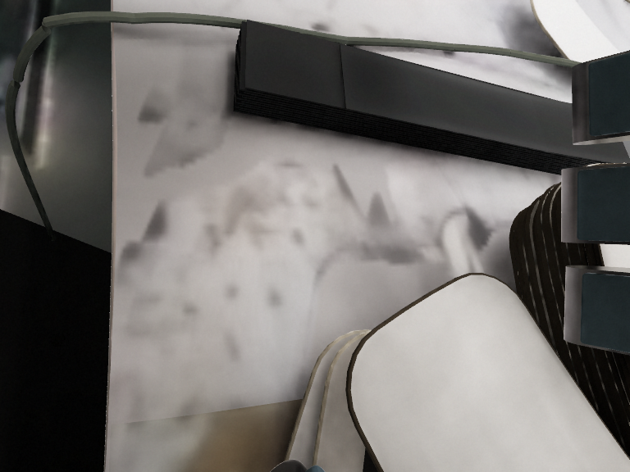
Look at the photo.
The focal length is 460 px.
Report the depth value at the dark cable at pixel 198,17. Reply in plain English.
The estimated depth of the dark cable at pixel 198,17 from the camera is 21.0 centimetres.

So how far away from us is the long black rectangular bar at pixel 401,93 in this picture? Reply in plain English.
From where the picture was taken, the long black rectangular bar at pixel 401,93 is about 22.2 centimetres away.

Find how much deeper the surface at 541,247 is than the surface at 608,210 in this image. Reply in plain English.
The camera's distance to the surface at 541,247 is greater than its distance to the surface at 608,210 by 5.3 centimetres.

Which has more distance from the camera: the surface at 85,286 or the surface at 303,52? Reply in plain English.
Comparing the surface at 85,286 and the surface at 303,52, the more distant object is the surface at 85,286.

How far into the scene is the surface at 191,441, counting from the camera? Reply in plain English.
The estimated depth of the surface at 191,441 from the camera is 14.5 centimetres.

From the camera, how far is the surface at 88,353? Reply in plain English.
The surface at 88,353 lies at roughly 44.6 centimetres from the camera.

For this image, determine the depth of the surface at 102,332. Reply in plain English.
The distance from the camera to the surface at 102,332 comes out to 45.8 centimetres.

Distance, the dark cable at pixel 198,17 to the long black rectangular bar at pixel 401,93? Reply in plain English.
The vector from the dark cable at pixel 198,17 to the long black rectangular bar at pixel 401,93 has a length of 10.0 centimetres.

